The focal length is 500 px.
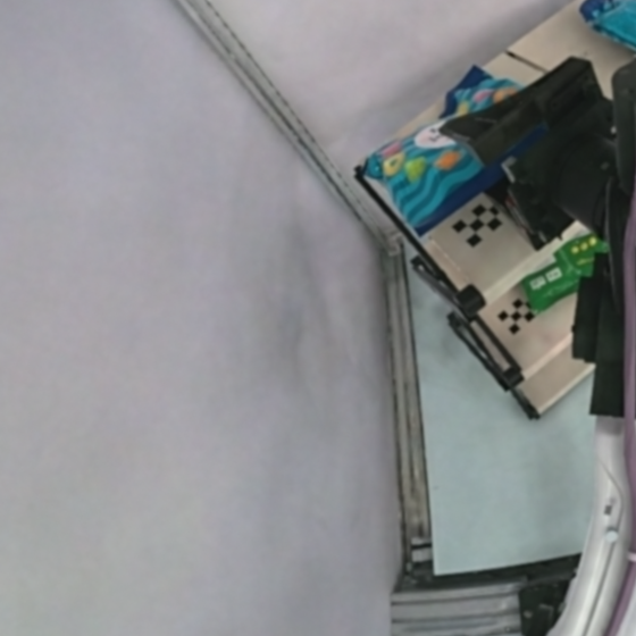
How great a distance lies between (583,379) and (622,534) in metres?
0.605

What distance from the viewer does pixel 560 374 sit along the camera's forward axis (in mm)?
717

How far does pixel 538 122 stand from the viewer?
11.18 inches

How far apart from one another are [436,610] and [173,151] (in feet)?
2.493

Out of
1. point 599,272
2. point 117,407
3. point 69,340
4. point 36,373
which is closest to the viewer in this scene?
point 599,272

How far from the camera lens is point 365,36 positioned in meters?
0.677

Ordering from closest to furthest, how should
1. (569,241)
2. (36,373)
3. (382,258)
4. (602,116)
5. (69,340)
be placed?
(602,116), (36,373), (69,340), (569,241), (382,258)

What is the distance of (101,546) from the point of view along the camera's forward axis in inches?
13.46

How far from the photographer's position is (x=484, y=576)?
678 mm

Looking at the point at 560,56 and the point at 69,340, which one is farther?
the point at 560,56

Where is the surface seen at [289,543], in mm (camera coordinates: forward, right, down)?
(550, -36, 269)

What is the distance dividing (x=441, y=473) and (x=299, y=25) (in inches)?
29.59

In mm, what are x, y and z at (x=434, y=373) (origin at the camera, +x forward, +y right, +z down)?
(868, 207, 101)

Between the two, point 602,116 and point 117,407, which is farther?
point 117,407

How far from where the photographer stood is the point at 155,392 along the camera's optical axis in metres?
0.442

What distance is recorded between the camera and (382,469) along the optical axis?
82.4 centimetres

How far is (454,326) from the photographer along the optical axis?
0.834 meters

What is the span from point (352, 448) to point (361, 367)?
0.524ft

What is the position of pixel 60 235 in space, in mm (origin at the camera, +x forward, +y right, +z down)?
(383, -222, -65)

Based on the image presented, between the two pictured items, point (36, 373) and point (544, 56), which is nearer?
point (36, 373)

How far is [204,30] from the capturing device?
0.630 metres

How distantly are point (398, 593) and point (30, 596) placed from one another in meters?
0.609

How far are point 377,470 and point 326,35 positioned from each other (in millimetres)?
711
